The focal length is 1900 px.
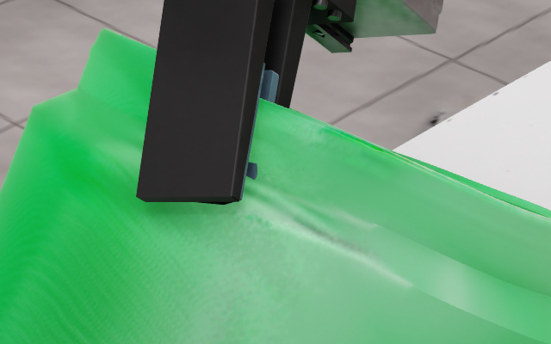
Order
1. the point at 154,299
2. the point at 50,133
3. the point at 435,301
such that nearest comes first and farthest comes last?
1. the point at 435,301
2. the point at 154,299
3. the point at 50,133

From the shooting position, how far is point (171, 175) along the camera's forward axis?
0.497 m

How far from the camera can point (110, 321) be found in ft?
1.674

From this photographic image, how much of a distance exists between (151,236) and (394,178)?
0.231 ft

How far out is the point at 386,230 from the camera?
0.482m

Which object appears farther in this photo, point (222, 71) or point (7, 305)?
point (7, 305)

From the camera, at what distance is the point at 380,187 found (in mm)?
481

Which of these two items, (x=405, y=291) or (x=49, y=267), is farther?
(x=49, y=267)

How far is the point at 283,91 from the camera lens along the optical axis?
1.666 feet

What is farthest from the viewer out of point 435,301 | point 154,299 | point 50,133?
point 50,133

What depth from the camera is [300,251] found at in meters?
0.482

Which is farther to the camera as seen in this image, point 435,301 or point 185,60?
point 185,60

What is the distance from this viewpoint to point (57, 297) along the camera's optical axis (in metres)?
0.522

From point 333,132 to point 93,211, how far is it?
76mm

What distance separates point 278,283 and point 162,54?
7.2 centimetres

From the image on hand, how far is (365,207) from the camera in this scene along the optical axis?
483 millimetres

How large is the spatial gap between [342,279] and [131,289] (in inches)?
2.50

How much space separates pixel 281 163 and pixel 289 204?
1.2 centimetres

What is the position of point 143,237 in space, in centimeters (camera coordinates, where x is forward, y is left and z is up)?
(50.8, 3.5, -1.8)

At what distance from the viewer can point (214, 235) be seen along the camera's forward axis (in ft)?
1.625

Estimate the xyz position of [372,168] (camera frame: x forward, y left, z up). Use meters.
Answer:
(0.481, -0.025, 0.001)

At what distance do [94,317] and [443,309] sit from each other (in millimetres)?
100

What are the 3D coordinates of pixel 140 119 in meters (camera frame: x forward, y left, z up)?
(0.523, 0.037, 0.015)
